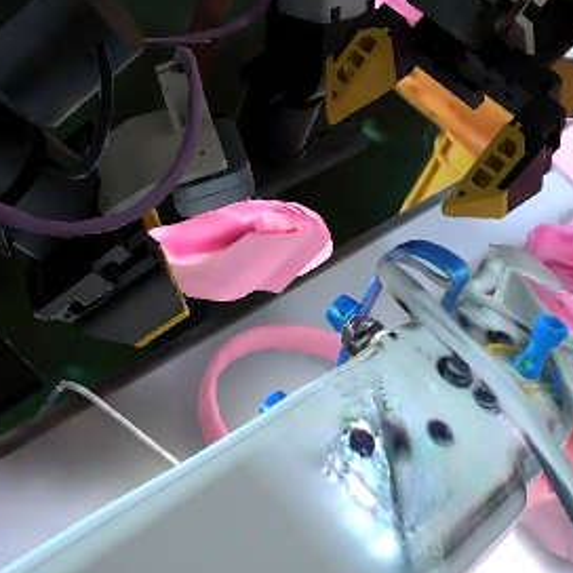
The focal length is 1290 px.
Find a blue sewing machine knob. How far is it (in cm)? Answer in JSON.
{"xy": [544, 340], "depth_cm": 60.7}
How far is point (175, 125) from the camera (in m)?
0.656
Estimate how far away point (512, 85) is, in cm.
76.0
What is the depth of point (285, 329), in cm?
92.5
